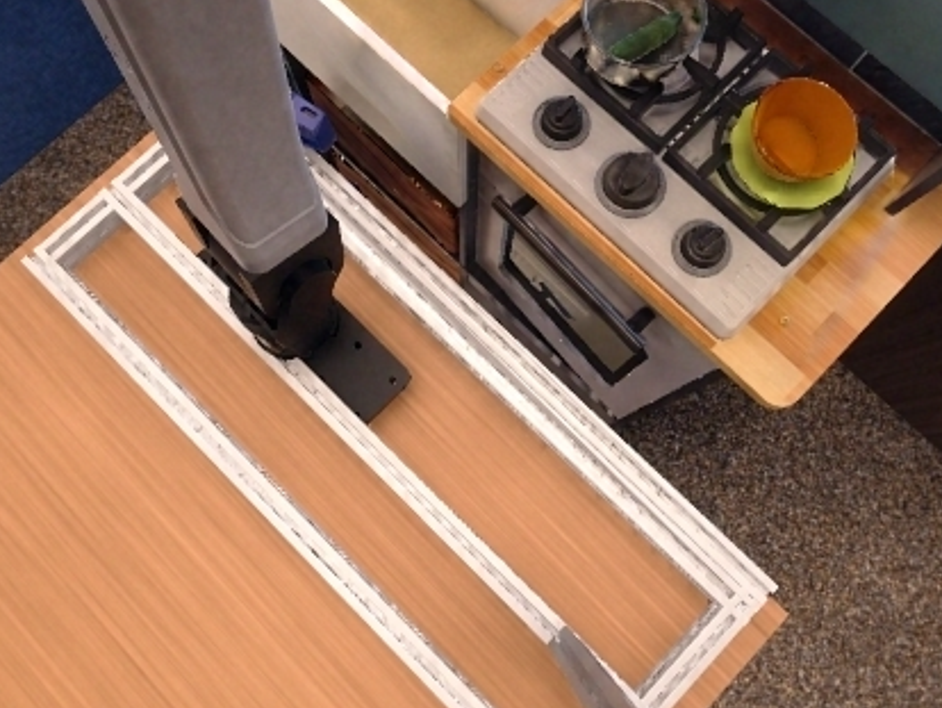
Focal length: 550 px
[request] Tell me how wide the stove knob at column 622, row 187 is.
A. 0.048 m B. 0.034 m C. 0.095 m D. 0.068 m
[reply] A
[request] How far off is the stove knob at column 622, row 187 from whoever took this picture?
A. 0.137 m B. 0.440 m C. 0.246 m
[reply] B
